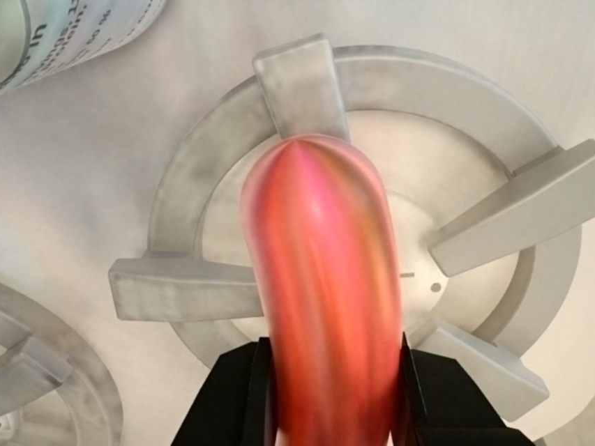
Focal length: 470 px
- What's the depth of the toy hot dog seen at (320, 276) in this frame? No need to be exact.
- approx. 3 in
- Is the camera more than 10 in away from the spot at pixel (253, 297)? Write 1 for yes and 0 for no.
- 0
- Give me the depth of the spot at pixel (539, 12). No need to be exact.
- approx. 4 in
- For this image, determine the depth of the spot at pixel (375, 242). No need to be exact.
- approx. 3 in
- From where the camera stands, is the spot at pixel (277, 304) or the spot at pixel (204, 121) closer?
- the spot at pixel (277, 304)
